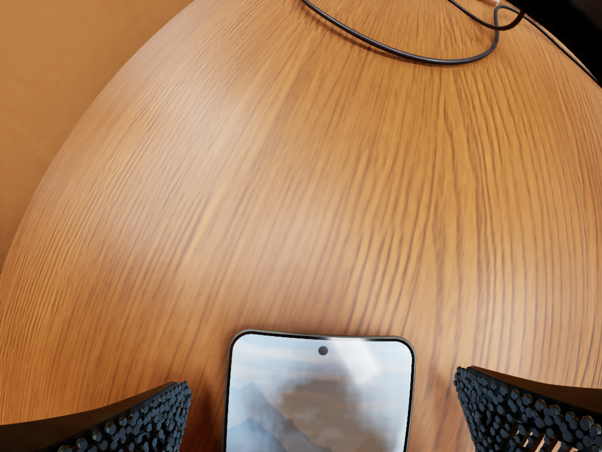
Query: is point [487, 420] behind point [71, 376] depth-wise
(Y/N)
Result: N.
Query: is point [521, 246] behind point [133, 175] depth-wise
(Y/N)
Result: N.
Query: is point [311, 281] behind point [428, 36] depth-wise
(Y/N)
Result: N.
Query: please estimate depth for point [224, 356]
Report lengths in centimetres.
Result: 11.2 centimeters.
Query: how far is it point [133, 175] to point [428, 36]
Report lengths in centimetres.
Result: 24.7 centimeters.
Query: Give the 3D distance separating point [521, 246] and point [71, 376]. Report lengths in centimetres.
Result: 25.4 centimeters.
